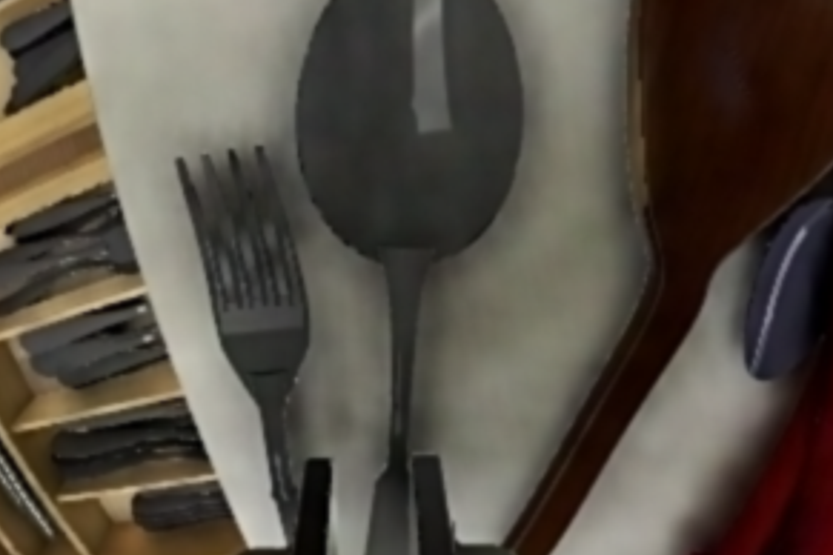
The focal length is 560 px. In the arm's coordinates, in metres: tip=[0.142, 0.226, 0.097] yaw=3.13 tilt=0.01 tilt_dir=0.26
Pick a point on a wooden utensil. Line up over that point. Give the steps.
Wooden utensil: pixel (725, 15)
Going straight down, the gripper lands at: (375, 443)
Error right in the picture ~ 0.074 m
Error up in the picture ~ 0.111 m
Picture right, in the arm's axes = (cos(yaw), sin(yaw)) = (cos(3.13), sin(3.13)) = (-1.000, 0.012)
Picture up, in the arm's axes = (-sin(yaw), cos(yaw)) = (-0.012, -1.000)
Move = error right * picture right + error up * picture up = 0.074 * (-1.000, 0.012) + 0.111 * (-0.012, -1.000) = (-0.075, -0.110) m
Goal = tip + move = (0.142, 0.226) + (-0.075, -0.110) = (0.067, 0.116) m
Distance to move = sqrt((-0.075)**2 + (-0.110)**2) = 0.133 m
Lined up before moving (within 0.02 m)? 0.133 >= 0.02, so no
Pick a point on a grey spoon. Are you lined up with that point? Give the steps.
Grey spoon: pixel (373, 164)
Going straight down, the gripper lands at: (375, 443)
Error right in the picture ~ 0.000 m
Error up in the picture ~ 0.071 m
Picture right, in the arm's axes = (cos(yaw), sin(yaw)) = (cos(3.13), sin(3.13)) = (-1.000, 0.012)
Picture up, in the arm's axes = (-sin(yaw), cos(yaw)) = (-0.012, -1.000)
Move = error right * picture right + error up * picture up = 0.000 * (-1.000, 0.012) + 0.071 * (-0.012, -1.000) = (-0.001, -0.071) m
Goal = tip + move = (0.142, 0.226) + (-0.001, -0.071) = (0.141, 0.155) m
Distance to move = sqrt((-0.001)**2 + (-0.071)**2) = 0.071 m
Lined up (within 0.02 m)? 0.071 >= 0.02, so no
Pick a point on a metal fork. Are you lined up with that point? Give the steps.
Metal fork: pixel (270, 370)
Going straight down, the gripper lands at: (375, 443)
Error right in the picture ~ -0.024 m
Error up in the picture ~ 0.025 m
Picture right, in the arm's axes = (cos(yaw), sin(yaw)) = (cos(3.13), sin(3.13)) = (-1.000, 0.012)
Picture up, in the arm's axes = (-sin(yaw), cos(yaw)) = (-0.012, -1.000)
Move = error right * picture right + error up * picture up = -0.024 * (-1.000, 0.012) + 0.025 * (-0.012, -1.000) = (0.024, -0.025) m
Goal = tip + move = (0.142, 0.226) + (0.024, -0.025) = (0.166, 0.201) m
Distance to move = sqrt(0.024**2 + (-0.025)**2) = 0.035 m
Lined up (within 0.02 m)? 0.035 >= 0.02, so no
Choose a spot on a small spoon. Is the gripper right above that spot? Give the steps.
Small spoon: pixel (788, 313)
Going straight down, the gripper lands at: (375, 443)
Error right in the picture ~ 0.112 m
Error up in the picture ~ 0.041 m
Picture right, in the arm's axes = (cos(yaw), sin(yaw)) = (cos(3.13), sin(3.13)) = (-1.000, 0.012)
Picture up, in the arm's axes = (-sin(yaw), cos(yaw)) = (-0.012, -1.000)
Move = error right * picture right + error up * picture up = 0.112 * (-1.000, 0.012) + 0.041 * (-0.012, -1.000) = (-0.112, -0.040) m
Goal = tip + move = (0.142, 0.226) + (-0.112, -0.040) = (0.030, 0.186) m
Distance to move = sqrt((-0.112)**2 + (-0.040)**2) = 0.119 m
Lined up (within 0.02 m)? 0.119 >= 0.02, so no
